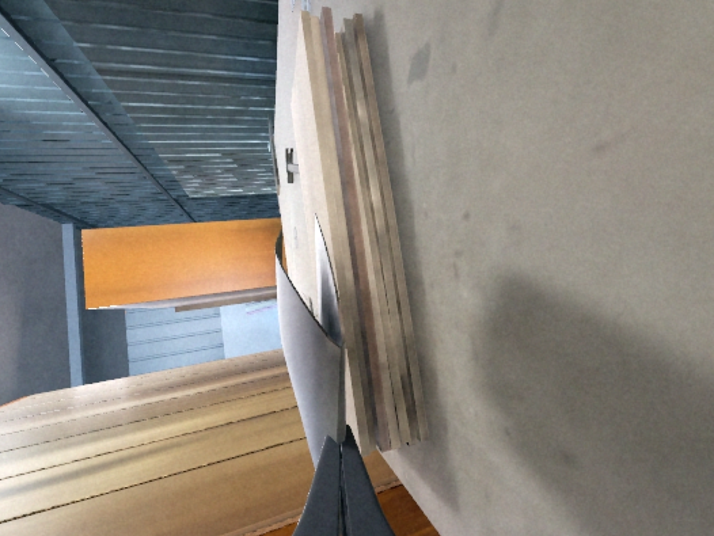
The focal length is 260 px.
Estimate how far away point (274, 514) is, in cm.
33.2
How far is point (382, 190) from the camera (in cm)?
28.6
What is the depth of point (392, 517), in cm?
35.3
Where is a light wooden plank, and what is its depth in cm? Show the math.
Location: (403, 308)
Endpoints: (357, 13), (424, 440)
Span in the image = √((424 - 357)² + (440 - 13)²) = 432 px
True span ≈ 47.9 cm
Distance from the camera = focal length × true span / span in the image = 260 × 47.9 / 432 = 28.8 cm
